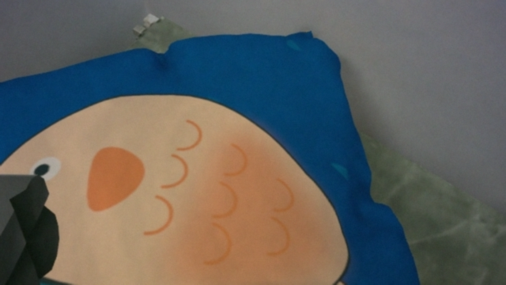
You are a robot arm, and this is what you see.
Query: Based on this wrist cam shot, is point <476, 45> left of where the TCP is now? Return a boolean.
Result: False
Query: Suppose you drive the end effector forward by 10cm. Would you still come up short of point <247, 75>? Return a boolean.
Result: True
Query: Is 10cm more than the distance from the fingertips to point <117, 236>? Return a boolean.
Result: False
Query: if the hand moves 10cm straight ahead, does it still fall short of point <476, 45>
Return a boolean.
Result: True
